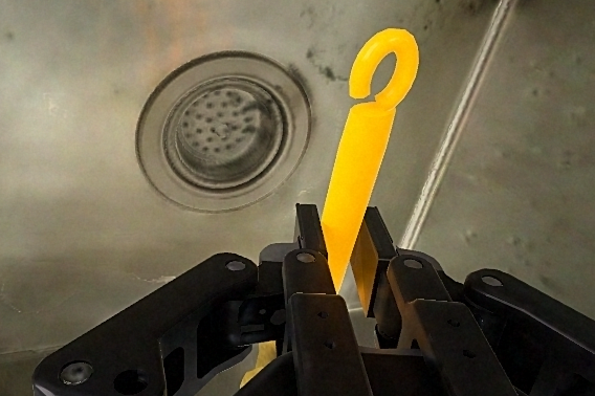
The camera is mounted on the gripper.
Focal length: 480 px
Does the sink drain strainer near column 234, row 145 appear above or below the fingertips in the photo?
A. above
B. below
A
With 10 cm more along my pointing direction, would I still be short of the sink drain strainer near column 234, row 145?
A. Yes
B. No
A
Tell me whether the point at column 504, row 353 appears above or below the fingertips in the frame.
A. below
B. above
A
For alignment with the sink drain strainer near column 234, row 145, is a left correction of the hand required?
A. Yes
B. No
A
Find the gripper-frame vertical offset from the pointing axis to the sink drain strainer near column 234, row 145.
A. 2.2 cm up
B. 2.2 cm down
B
